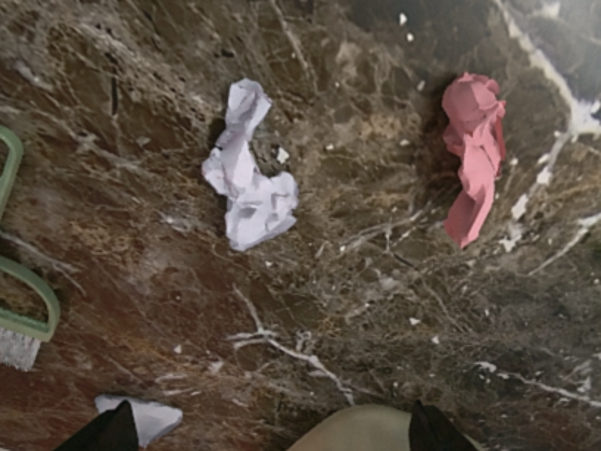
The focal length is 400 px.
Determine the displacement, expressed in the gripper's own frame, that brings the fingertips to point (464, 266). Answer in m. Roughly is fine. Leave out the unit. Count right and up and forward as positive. [0.10, -0.03, 0.15]
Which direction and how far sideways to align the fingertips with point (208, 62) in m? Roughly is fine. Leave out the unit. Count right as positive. -0.04
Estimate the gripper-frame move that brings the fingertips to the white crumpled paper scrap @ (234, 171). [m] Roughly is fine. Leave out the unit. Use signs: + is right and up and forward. [-0.02, 0.04, 0.10]
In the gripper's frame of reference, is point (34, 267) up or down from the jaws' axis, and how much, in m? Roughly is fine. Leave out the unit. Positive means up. -0.02
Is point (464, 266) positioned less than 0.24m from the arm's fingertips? Yes
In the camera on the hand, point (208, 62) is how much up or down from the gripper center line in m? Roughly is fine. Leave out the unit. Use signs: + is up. 0.09
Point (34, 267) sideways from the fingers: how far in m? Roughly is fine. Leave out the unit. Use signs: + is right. -0.15
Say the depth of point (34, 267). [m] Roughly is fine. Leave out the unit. 0.23
